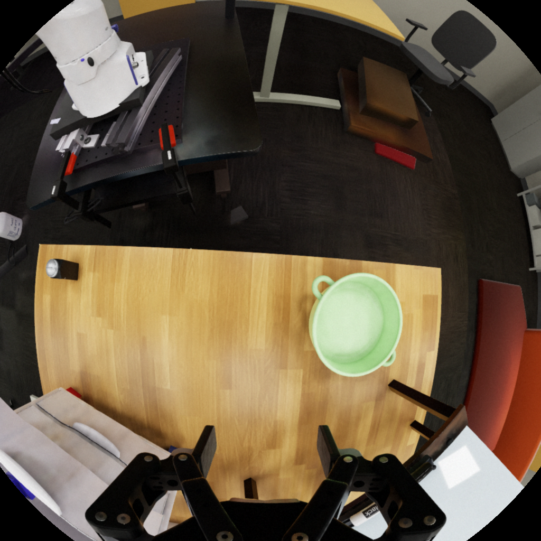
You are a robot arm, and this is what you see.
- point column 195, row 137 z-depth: 38.5 cm
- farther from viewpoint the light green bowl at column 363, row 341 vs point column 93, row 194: point column 93, row 194
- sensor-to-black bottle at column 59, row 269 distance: 27.3 cm
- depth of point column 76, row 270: 32.2 cm
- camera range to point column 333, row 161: 123.1 cm
